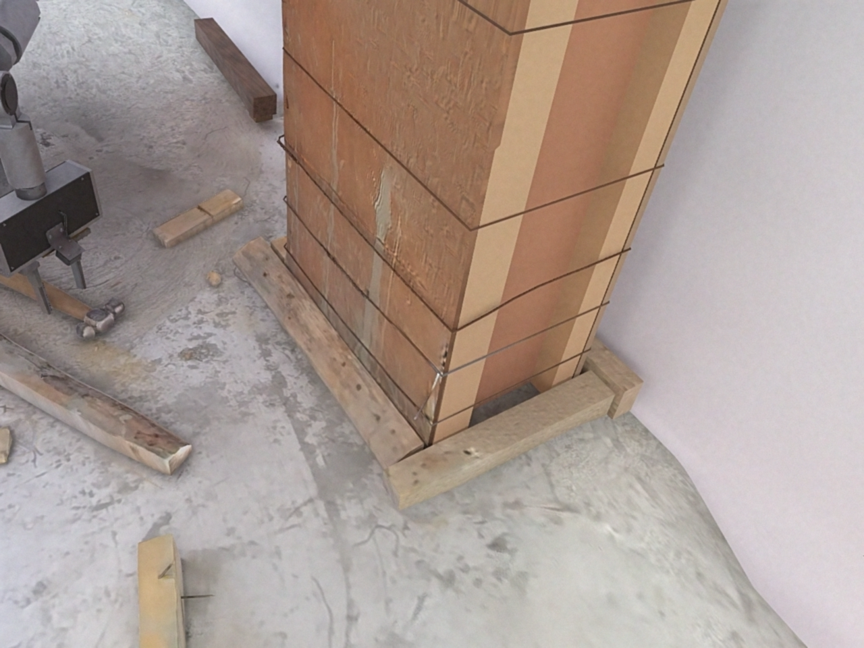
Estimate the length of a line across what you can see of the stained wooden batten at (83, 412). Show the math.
True size ≈ 5.4 cm
Edge pixels: (75, 428), (97, 389)
Apparent size = √((97 - 75)² + (428 - 389)²) = 45 px
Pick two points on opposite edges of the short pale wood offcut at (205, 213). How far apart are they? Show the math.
True size ≈ 16.3 cm
Edge pixels: (157, 240), (239, 196)
Apparent size = √((239 - 157)² + (240 - 196)²) = 93 px
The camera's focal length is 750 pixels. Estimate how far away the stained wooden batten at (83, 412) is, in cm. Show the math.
Depth = focal length · true size / apparent size = 750 · 5.4 / 45 = 90.0 cm
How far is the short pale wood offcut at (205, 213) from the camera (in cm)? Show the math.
Depth = focal length · true size / apparent size = 750 · 16.3 / 93 = 131.5 cm
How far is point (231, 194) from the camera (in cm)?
129.7
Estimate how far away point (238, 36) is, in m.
1.77
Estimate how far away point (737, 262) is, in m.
0.90
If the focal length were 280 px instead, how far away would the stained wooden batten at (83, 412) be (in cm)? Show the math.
Depth = focal length · true size / apparent size = 280 · 5.4 / 45 = 33.6 cm
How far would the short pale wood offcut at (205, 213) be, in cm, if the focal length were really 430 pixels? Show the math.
Depth = focal length · true size / apparent size = 430 · 16.3 / 93 = 75.4 cm
